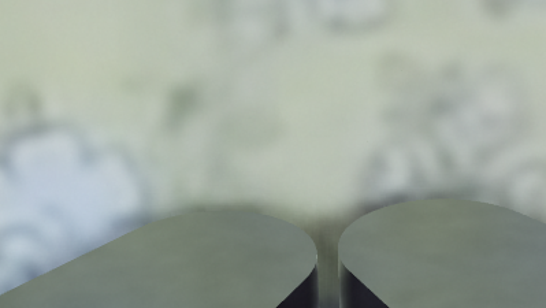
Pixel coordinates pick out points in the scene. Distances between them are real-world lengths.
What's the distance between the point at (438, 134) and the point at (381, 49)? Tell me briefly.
Somewhere around 1.2 cm.
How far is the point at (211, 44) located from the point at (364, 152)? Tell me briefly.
2.2 cm
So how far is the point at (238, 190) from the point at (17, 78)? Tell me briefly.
It's about 3.0 cm.
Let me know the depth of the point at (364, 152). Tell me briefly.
The depth is 14.7 cm.
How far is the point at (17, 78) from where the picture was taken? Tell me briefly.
It's roughly 14.8 cm from the lens.
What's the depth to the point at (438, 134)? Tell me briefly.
The depth is 14.7 cm.
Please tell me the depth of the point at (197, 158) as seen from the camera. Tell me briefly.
Approximately 14.8 cm.
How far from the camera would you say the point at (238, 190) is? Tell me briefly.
About 14.7 cm from the camera.
